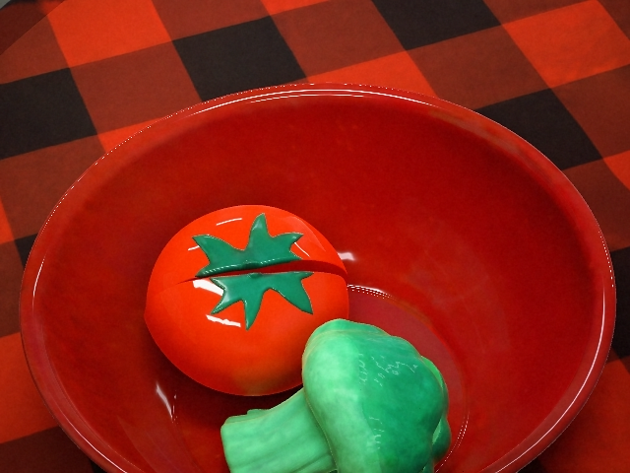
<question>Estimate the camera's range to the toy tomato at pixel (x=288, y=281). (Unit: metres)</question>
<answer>I'd estimate 0.418 m.</answer>
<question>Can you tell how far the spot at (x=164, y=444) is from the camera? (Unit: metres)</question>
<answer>It's 0.426 m away.</answer>
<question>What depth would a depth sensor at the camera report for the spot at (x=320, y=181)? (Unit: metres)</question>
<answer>It's roughly 0.468 m from the lens.</answer>
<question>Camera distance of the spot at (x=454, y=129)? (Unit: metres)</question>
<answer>0.446 m, roughly.</answer>
